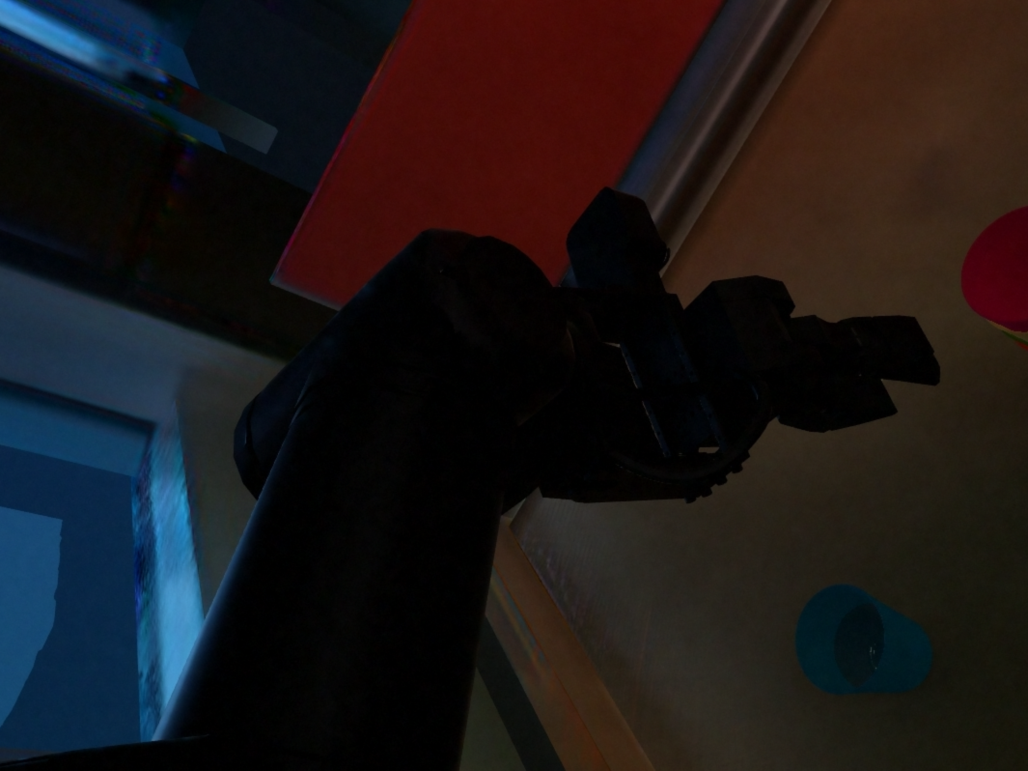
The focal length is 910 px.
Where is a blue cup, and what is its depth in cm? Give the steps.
Pixel: (839, 621)
Endpoints: (795, 639), (929, 639)
Apparent span = 929 − 795 = 134 px
Real span ≈ 9.9 cm
Distance from the camera = focal length × real span / apparent span = 910 × 9.9 / 134 = 67.2 cm
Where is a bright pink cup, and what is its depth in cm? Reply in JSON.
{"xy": [1007, 266], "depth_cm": 59.3}
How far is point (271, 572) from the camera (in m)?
0.233
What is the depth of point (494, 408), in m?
0.305
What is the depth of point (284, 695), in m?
0.204
